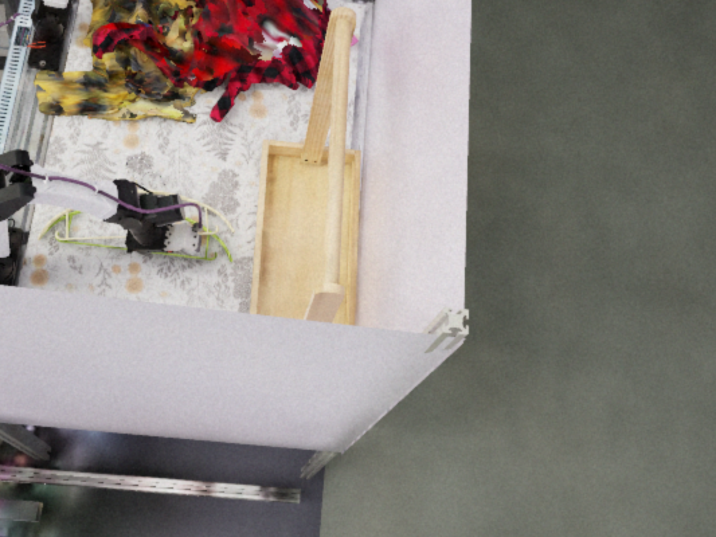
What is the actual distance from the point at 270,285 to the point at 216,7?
2.220 feet

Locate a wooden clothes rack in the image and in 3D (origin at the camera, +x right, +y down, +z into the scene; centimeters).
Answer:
(325,249), at (-5.2, -3.1, 132.0)

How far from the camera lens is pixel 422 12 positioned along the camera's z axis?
1.464m

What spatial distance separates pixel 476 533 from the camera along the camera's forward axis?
251.6cm

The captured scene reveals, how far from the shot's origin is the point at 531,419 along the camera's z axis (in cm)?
267.6

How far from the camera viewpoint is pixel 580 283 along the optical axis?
2.881m

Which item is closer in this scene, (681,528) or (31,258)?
(31,258)

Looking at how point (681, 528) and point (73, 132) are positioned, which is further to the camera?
point (681, 528)

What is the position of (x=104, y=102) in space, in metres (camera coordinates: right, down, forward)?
(-0.594, -0.387, 1.933)

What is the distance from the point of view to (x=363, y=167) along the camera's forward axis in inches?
81.15

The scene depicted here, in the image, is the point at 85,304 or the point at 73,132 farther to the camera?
the point at 73,132

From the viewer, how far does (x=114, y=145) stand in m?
1.941

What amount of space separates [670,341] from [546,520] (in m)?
0.802

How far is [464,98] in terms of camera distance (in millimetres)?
1068

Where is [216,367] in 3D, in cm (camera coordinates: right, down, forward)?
(-19.8, 14.0, 114.4)

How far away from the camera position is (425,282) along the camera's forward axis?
116.9 centimetres

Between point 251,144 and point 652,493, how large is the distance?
1.747 meters

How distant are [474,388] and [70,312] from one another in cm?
191.5
